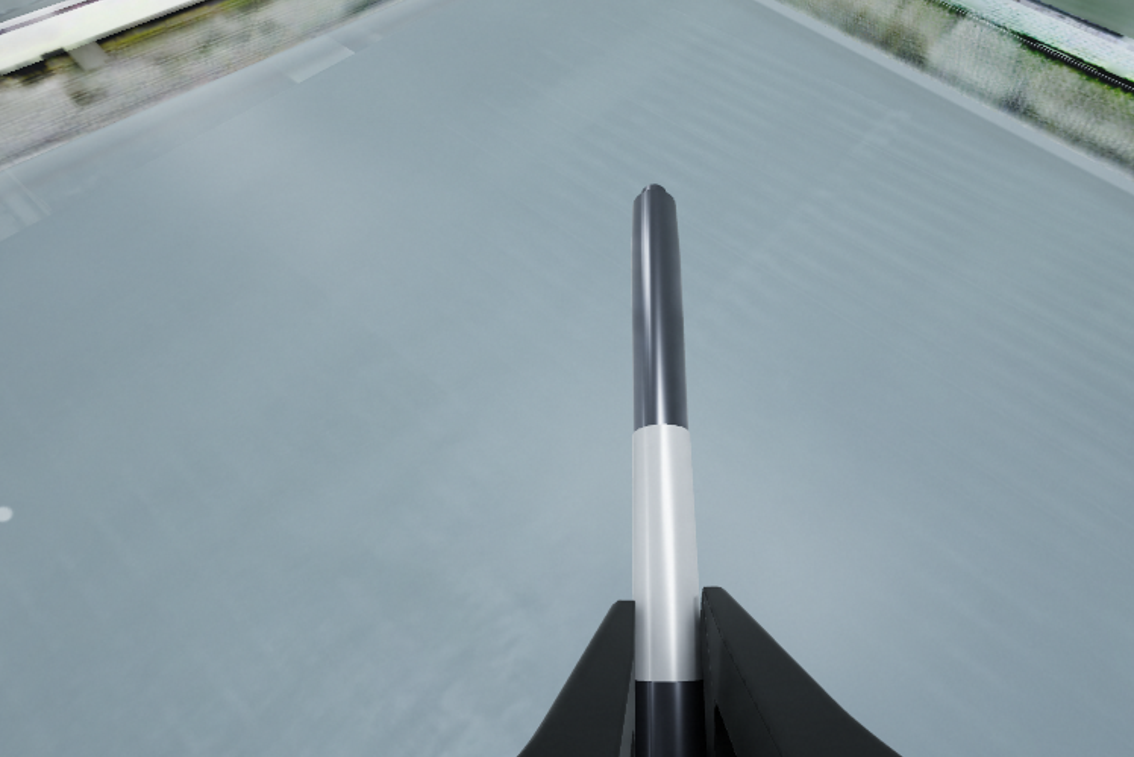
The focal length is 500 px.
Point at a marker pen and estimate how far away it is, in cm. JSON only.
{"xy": [676, 674], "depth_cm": 6.8}
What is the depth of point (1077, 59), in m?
0.173
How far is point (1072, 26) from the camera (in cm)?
18.2
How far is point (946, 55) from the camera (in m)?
0.198
